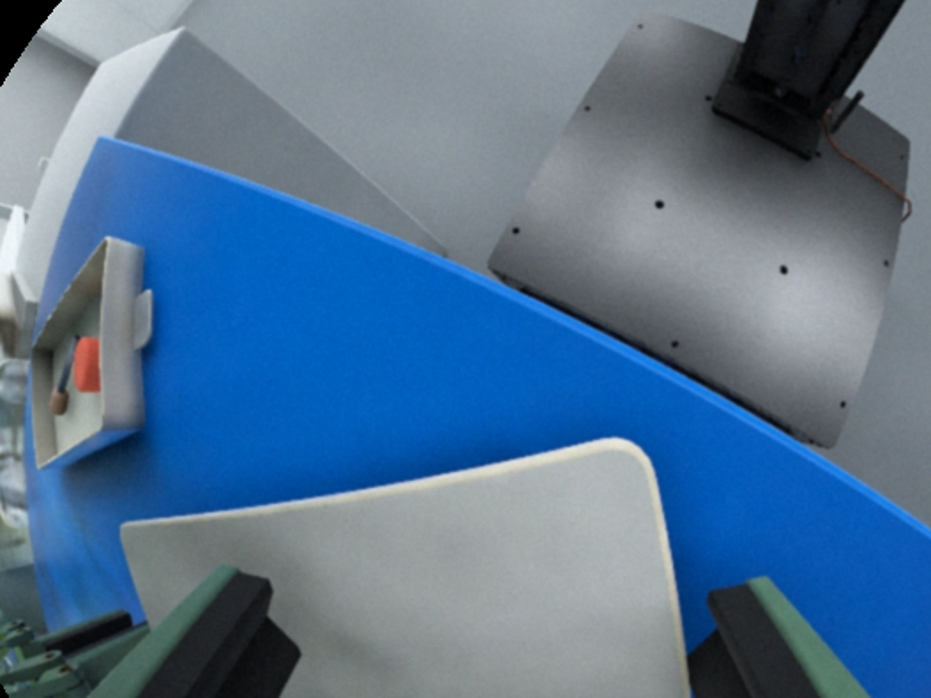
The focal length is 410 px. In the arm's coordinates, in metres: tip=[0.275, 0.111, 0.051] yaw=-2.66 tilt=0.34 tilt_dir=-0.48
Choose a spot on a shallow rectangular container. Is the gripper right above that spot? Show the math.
Shallow rectangular container: pixel (117, 410)
Where the gripper would land: (509, 558)
Error right in the picture: about -0.164 m
Error up in the picture: about 0.030 m
Picture right, in the arm's axes = (cos(yaw), sin(yaw)) = (cos(-2.66), sin(-2.66)) = (-0.886, -0.463)
Picture up, in the arm's axes = (-sin(yaw), cos(yaw)) = (0.463, -0.886)
Move = error right * picture right + error up * picture up = -0.164 * (-0.886, -0.463) + 0.030 * (0.463, -0.886) = (0.159, 0.049) m
Target = tip + move = (0.275, 0.111) + (0.159, 0.049) = (0.434, 0.160) m
Distance to move = sqrt(0.159^2 + 0.049^2) = 0.166 m
Lined up (within 0.02 m)? 0.166 >= 0.02, so no
